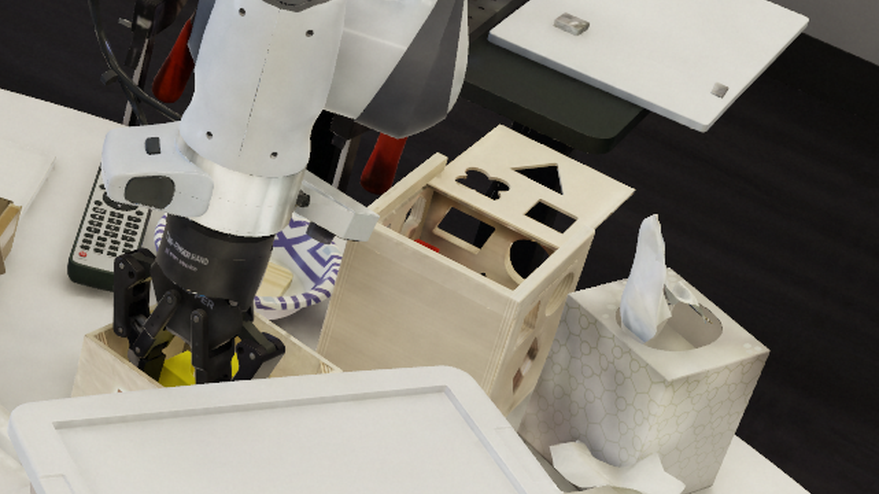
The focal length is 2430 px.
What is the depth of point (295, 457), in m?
1.56
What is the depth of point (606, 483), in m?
1.69
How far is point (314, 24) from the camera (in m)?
1.52
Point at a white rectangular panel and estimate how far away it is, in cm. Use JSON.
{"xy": [632, 8], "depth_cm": 214.6}
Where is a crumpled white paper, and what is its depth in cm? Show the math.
Position in the image: (572, 465)
Opposite edges: (555, 468), (684, 489)
Span in the image = √((684 − 555)² + (489 − 468)²) = 131 px
Physical span ≈ 9.6 cm
Depth = focal length × physical span / span in the image = 2430 × 9.6 / 131 = 178.1 cm
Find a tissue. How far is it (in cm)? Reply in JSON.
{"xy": [641, 286], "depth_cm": 174.1}
